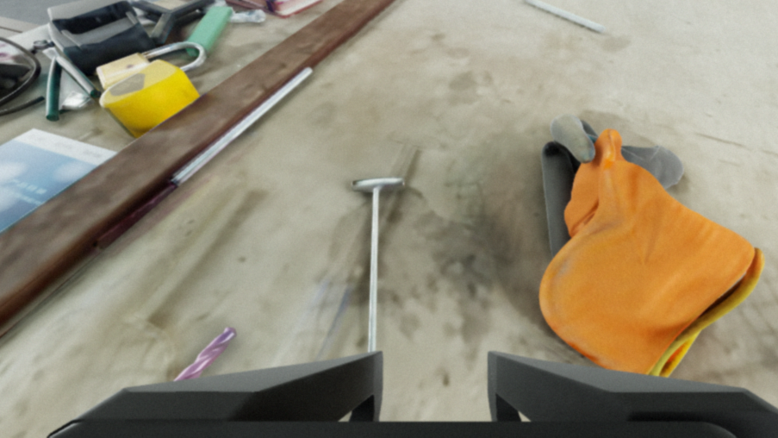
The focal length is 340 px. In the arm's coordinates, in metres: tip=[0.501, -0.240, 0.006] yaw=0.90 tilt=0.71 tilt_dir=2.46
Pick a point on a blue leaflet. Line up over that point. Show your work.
Blue leaflet: at (60, 159)
Where the gripper would land: (434, 410)
Gap right in the image ≈ -0.285 m
Gap up in the image ≈ 0.160 m
Image right, in the arm's axes = (cos(yaw), sin(yaw)) = (cos(0.90), sin(0.90)) = (0.622, 0.783)
Image up, in the arm's axes = (-sin(yaw), cos(yaw)) = (-0.783, 0.622)
Move = gap right × image right + gap up × image up = -0.285 × (0.622, 0.783) + 0.160 × (-0.783, 0.622) = (-0.303, -0.124) m
Target = tip + move = (0.501, -0.240) + (-0.303, -0.124) = (0.198, -0.364) m
Distance to move = √((-0.303)² + (-0.124)²) = 0.327 m
Already lined up (within 0.02 m)? 0.327 ≥ 0.02, so no
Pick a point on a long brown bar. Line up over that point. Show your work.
Long brown bar: at (154, 161)
Where the gripper would land: (434, 410)
Gap right in the image ≈ -0.207 m
Gap up in the image ≈ 0.153 m
Image right, in the arm's axes = (cos(yaw), sin(yaw)) = (cos(0.90), sin(0.90)) = (0.622, 0.783)
Image up, in the arm's axes = (-sin(yaw), cos(yaw)) = (-0.783, 0.622)
Move = gap right × image right + gap up × image up = -0.207 × (0.622, 0.783) + 0.153 × (-0.783, 0.622) = (-0.249, -0.067) m
Target = tip + move = (0.501, -0.240) + (-0.249, -0.067) = (0.252, -0.307) m
Distance to move = √((-0.249)² + (-0.067)²) = 0.258 m
Already lined up (within 0.02 m)? 0.258 ≥ 0.02, so no
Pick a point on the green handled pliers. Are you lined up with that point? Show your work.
Green handled pliers: at (65, 96)
Where the gripper would land: (434, 410)
Gap right in the image ≈ -0.351 m
Gap up in the image ≈ 0.251 m
Image right, in the arm's axes = (cos(yaw), sin(yaw)) = (cos(0.90), sin(0.90)) = (0.622, 0.783)
Image up, in the arm's axes = (-sin(yaw), cos(yaw)) = (-0.783, 0.622)
Move = gap right × image right + gap up × image up = -0.351 × (0.622, 0.783) + 0.251 × (-0.783, 0.622) = (-0.415, -0.119) m
Target = tip + move = (0.501, -0.240) + (-0.415, -0.119) = (0.086, -0.359) m
Distance to move = √((-0.415)² + (-0.119)²) = 0.432 m
Lined up (within 0.02 m)? 0.432 ≥ 0.02, so no
